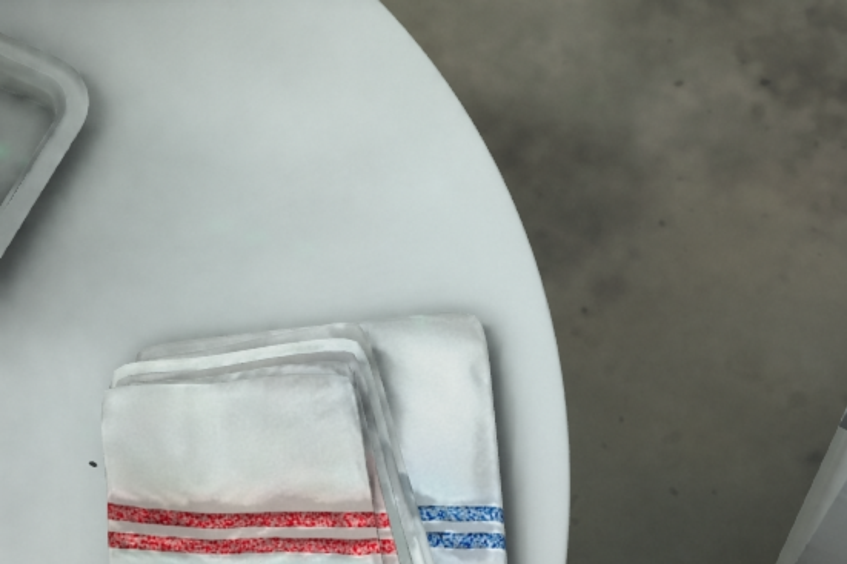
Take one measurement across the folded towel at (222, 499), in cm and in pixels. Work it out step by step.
Actual size ~ 16.0 cm
Edge pixels: (107, 521), (405, 464)
Size in pixels = sqrt((405 - 107)**2 + (521 - 464)**2) = 303 px
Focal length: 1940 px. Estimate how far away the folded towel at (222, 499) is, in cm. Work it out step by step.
Distance = focal length * actual size / size in pixels = 1940 * 16.0 / 303 = 102.4 cm
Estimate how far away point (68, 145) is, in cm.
111.1
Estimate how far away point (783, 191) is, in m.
1.924
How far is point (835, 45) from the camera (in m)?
1.982
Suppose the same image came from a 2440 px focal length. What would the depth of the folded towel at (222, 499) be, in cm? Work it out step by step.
Distance = focal length * actual size / size in pixels = 2440 * 16.0 / 303 = 128.8 cm
